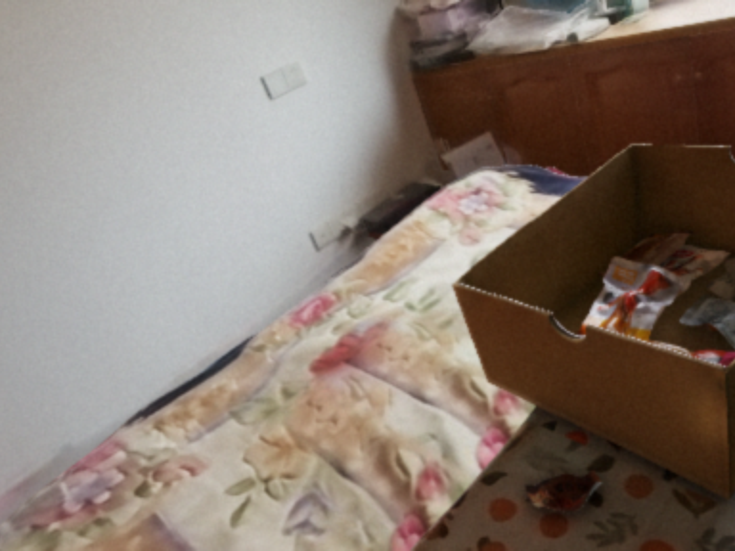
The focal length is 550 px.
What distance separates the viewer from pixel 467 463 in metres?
0.833

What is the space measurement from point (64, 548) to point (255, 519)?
310 mm

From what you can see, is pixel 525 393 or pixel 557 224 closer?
pixel 525 393

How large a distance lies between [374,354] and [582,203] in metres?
0.649

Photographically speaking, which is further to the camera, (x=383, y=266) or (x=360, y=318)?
(x=383, y=266)

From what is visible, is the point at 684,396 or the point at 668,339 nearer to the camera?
the point at 684,396

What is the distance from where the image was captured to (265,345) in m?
1.317

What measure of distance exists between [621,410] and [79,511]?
94.8cm

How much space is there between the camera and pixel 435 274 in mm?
1335

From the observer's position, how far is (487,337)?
19.96 inches

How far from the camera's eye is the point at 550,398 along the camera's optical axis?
0.482 metres

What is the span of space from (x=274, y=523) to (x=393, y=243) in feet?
2.689

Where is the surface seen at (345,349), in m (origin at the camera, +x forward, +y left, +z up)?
(1.202, 0.047, -0.161)

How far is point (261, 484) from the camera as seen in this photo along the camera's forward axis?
0.939 meters

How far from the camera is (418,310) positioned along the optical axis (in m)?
1.230

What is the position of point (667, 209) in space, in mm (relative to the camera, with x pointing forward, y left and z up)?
(626, -354, 78)

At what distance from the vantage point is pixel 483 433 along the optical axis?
0.871m
